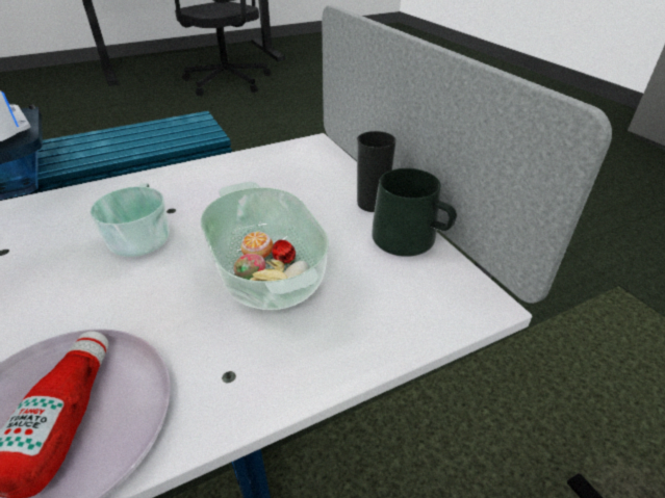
Question: what is distance of the red round fruit at (286, 254) to the camera
(in centimeters) Format: JSON
Answer: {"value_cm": 77.1}

Question: Depth estimate for the green cup at (136, 211), please. (in centimeters) Format: JSON
Answer: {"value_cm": 88.6}

Question: When you look at this picture and think about how far things are from the camera, which would you say is nearer, the red ketchup bottle at (32, 445) or point (351, 164)? Format: JSON
Answer: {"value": "red ketchup bottle at (32, 445)"}

Question: Guess how far point (653, 390) is from the lens. (in centimeters) Format: JSON
Answer: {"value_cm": 126.9}

Question: Which is further off, point (310, 319) or point (220, 150)? Format: JSON
Answer: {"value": "point (220, 150)"}

Question: Compared with point (192, 122), is point (340, 173) farther from the camera? Format: JSON
Answer: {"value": false}

